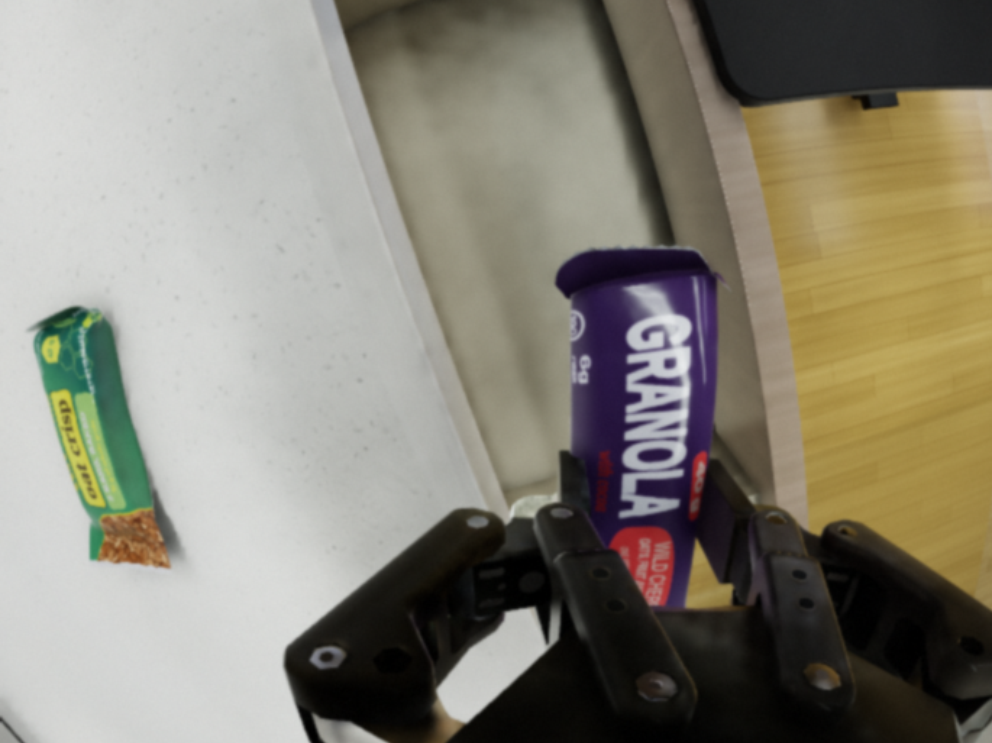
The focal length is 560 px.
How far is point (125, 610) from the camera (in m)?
0.254
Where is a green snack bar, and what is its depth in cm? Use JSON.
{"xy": [68, 361], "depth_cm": 17.0}
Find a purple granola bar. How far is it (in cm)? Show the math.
Position in the image: (662, 443)
Edges: (570, 413), (712, 431)
Span in the image = sqrt((712 - 570)^2 + (431 - 413)^2) = 143 px
Real span: about 4.0 cm
Distance = focal length * real span / span in the image = 560 * 4.0 / 143 = 15.7 cm
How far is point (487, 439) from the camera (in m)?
0.394
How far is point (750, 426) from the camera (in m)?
0.295
